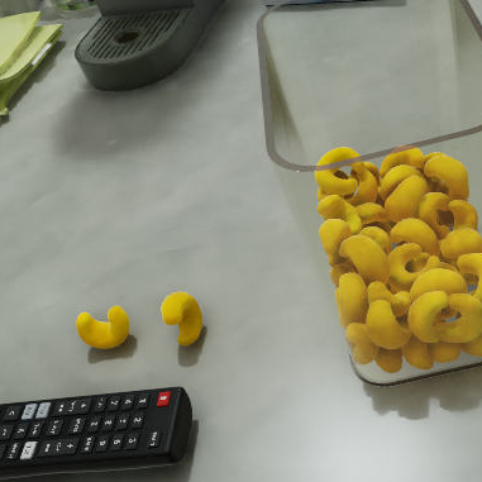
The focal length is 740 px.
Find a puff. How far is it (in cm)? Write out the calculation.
Pixel: (192, 321)
Endpoints: (169, 295), (197, 337)
Apparent size = √((197 - 169)² + (337 - 295)²) = 50 px
Physical size ≈ 3.1 cm
Depth = focal length × physical size / apparent size = 740 × 3.1 / 50 = 45.9 cm
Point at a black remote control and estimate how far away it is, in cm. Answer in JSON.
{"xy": [68, 425], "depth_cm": 39.1}
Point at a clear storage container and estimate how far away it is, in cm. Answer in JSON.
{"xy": [442, 259], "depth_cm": 32.3}
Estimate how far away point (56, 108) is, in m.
0.693
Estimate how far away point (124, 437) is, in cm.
37.7
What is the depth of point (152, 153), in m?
0.601
